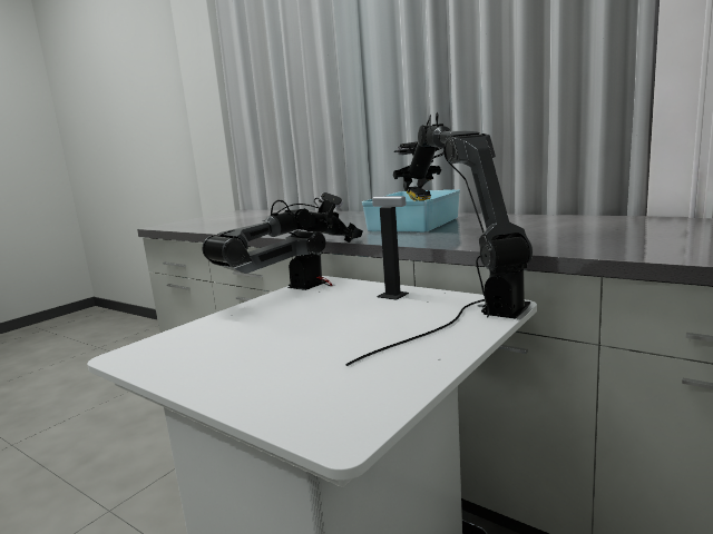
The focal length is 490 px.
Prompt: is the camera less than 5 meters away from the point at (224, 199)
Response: Yes.

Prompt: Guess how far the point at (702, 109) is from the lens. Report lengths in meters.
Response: 1.36

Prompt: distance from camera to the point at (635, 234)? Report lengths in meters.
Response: 1.27

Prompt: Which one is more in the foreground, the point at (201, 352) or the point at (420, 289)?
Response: point at (201, 352)

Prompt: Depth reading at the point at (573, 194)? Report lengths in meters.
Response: 1.68

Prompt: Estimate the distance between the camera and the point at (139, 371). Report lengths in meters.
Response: 0.92

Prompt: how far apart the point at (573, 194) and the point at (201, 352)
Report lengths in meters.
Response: 1.33

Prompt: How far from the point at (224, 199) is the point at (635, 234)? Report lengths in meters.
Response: 2.12

